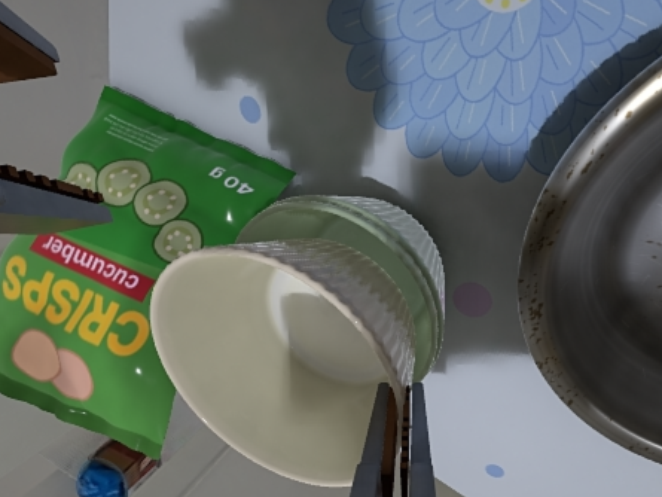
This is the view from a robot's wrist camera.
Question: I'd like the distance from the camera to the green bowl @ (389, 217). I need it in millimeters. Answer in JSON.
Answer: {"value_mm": 192}

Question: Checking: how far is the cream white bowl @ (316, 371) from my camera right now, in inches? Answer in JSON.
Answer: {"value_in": 8.6}

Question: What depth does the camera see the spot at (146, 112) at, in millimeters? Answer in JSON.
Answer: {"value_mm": 302}

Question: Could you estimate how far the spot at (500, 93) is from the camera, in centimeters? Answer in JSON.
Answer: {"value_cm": 19.0}

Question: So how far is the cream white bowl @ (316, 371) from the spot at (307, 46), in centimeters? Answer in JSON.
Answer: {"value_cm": 17.1}

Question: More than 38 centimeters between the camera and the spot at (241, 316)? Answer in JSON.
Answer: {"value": false}

